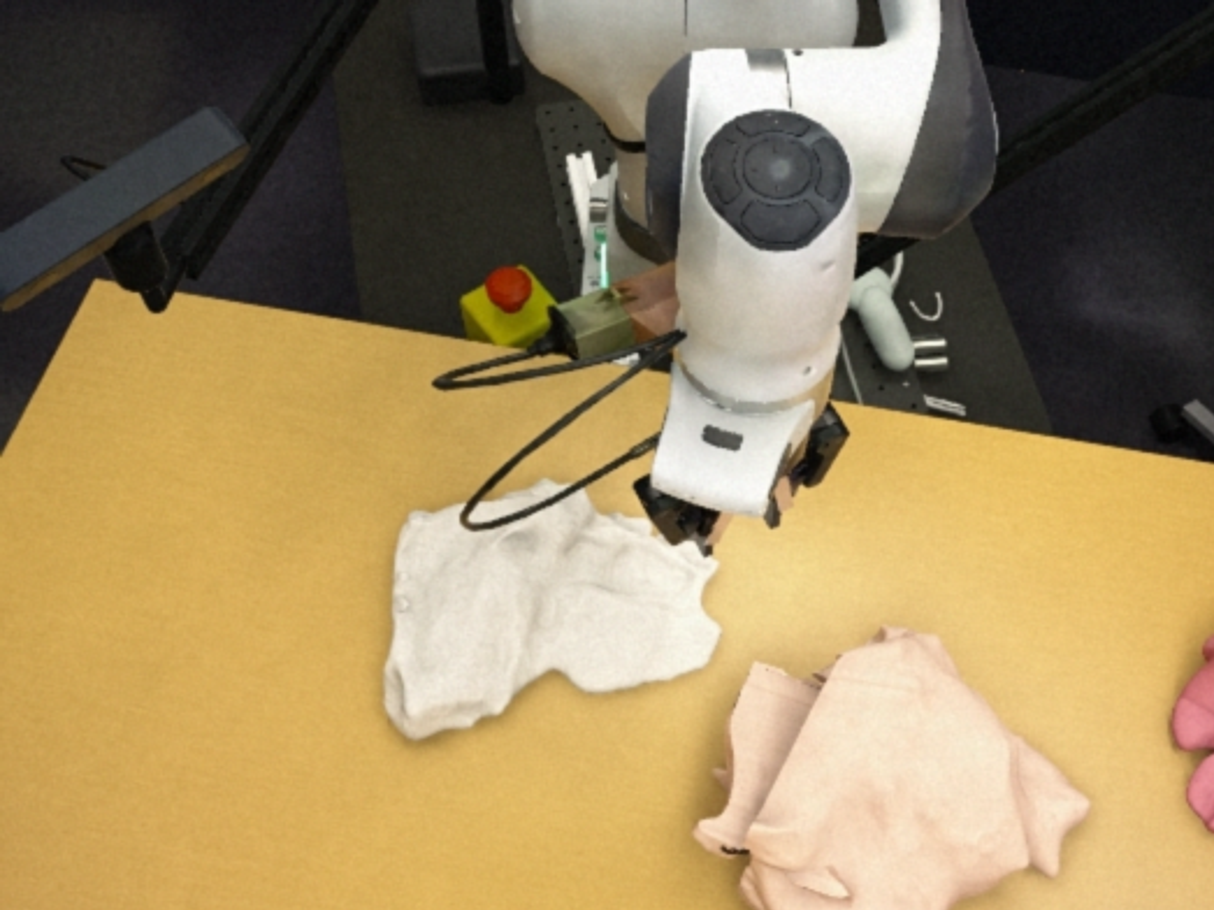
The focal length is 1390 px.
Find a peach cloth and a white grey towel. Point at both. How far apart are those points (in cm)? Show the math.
Peach cloth: pixel (899, 825), depth ~ 93.3 cm
White grey towel: pixel (576, 609), depth ~ 107.4 cm
Gap in the image plane ~ 26.8 cm
Depth gap = 107.4 - 93.3 = 14.1 cm
Total distance = sqrt(gap in the image plane**2 + depth gap**2) = sqrt(26.8**2 + 14.1**2) = 30.3 cm
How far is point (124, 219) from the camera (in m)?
0.822
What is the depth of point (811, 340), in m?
0.680
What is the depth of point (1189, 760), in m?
1.059
